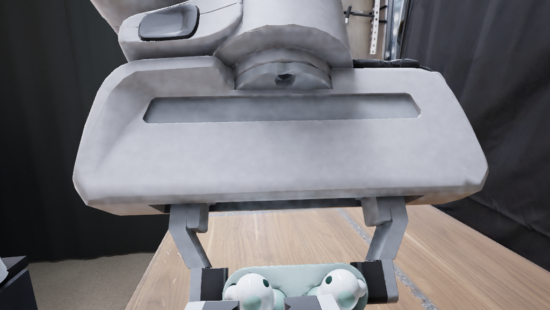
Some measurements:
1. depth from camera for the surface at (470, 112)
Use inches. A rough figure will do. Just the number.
28
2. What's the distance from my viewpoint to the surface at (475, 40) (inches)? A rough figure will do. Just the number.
28
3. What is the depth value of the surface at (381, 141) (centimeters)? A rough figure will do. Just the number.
14
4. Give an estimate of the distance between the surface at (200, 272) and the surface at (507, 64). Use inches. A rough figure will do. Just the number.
31
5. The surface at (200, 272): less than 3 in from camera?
no
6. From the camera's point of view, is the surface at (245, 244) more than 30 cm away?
yes
